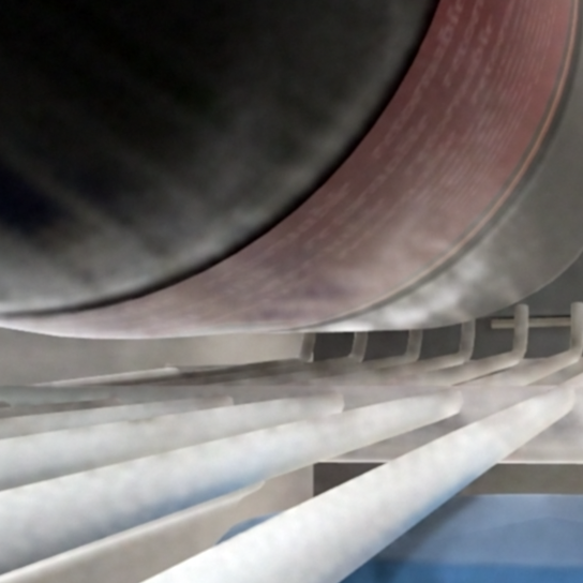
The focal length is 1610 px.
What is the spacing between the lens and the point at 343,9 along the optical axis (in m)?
0.120

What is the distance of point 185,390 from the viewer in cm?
15.1

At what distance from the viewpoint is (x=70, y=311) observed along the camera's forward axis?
0.475 feet

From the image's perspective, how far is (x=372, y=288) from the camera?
18.5 centimetres

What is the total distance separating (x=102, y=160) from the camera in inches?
4.43

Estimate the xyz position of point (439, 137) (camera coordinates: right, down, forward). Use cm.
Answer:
(1.4, -1.4, 14.9)

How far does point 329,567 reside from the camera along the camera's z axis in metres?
0.042

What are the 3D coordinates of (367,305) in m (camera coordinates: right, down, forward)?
(0.009, 0.002, 0.201)

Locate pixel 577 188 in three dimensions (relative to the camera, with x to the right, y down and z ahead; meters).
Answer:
(0.044, -0.016, 0.248)

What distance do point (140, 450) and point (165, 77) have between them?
0.029m

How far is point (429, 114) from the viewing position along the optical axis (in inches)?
5.64

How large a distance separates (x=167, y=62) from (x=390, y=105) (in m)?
0.032

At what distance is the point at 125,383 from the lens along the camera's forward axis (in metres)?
0.213

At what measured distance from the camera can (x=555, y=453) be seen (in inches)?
5.61
